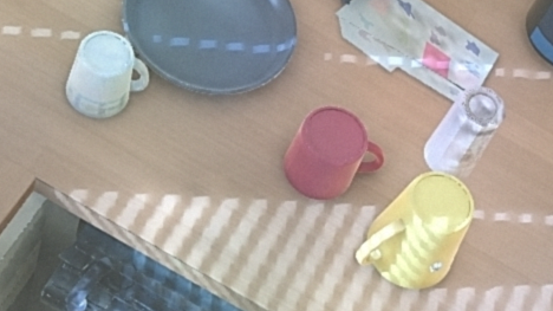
the red mug at column 317, row 146_width (meters) = 0.11
estimated depth of the dark plate (meters) = 1.77
